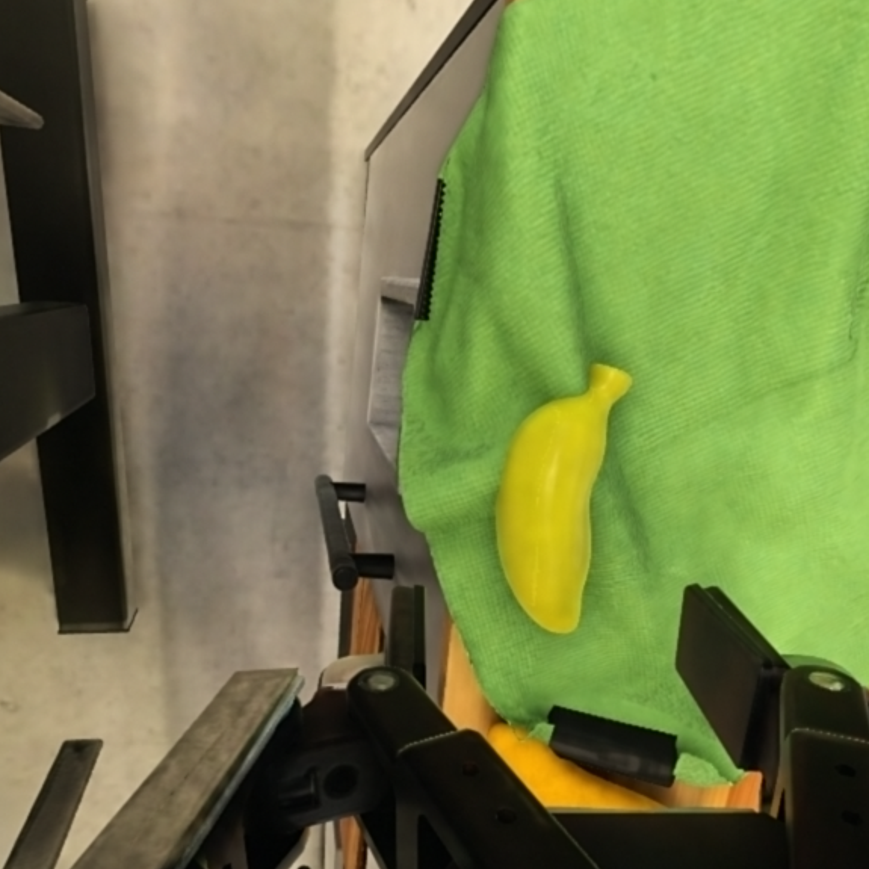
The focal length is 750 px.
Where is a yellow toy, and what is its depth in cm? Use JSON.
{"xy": [558, 523], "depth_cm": 23.8}
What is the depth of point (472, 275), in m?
0.25
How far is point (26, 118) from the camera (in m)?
0.25
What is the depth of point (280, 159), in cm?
73.9
